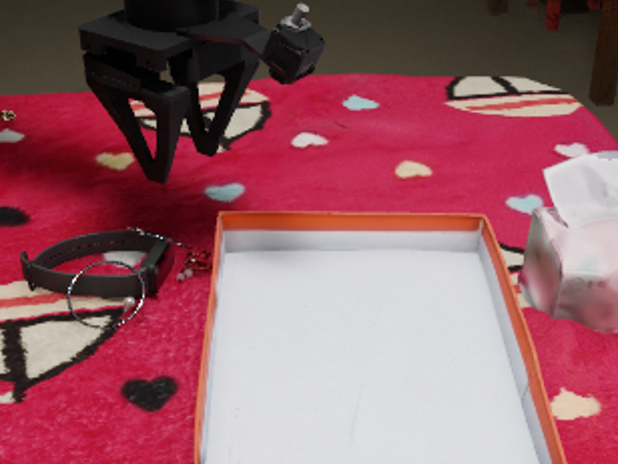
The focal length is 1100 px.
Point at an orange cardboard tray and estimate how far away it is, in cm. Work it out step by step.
Pixel: (305, 430)
Edge pixels: (198, 383), (541, 378)
Apparent size = √((541 - 198)² + (383 - 378)²) = 343 px
True size ≈ 19.9 cm
Depth = focal length · true size / apparent size = 1100 · 19.9 / 343 = 63.8 cm
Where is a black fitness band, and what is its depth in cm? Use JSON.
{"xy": [165, 256], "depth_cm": 73.5}
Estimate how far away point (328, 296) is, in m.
0.734
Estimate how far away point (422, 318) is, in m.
0.723
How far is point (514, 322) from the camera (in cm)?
68.7
